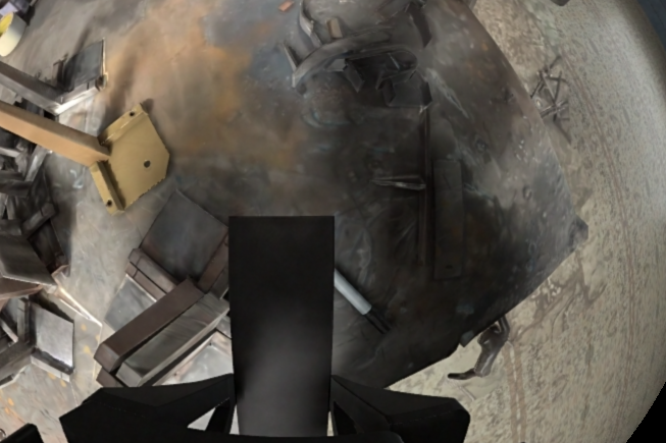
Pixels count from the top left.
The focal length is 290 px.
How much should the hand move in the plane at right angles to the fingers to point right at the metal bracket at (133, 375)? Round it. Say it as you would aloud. Left: ten centimetres; down: three centimetres.
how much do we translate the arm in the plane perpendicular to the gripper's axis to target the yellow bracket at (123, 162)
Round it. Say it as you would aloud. Left: twenty-three centimetres; up: sixteen centimetres.
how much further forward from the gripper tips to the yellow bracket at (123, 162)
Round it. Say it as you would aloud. Twenty-three centimetres.
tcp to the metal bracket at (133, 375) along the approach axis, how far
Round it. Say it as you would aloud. Three centimetres.
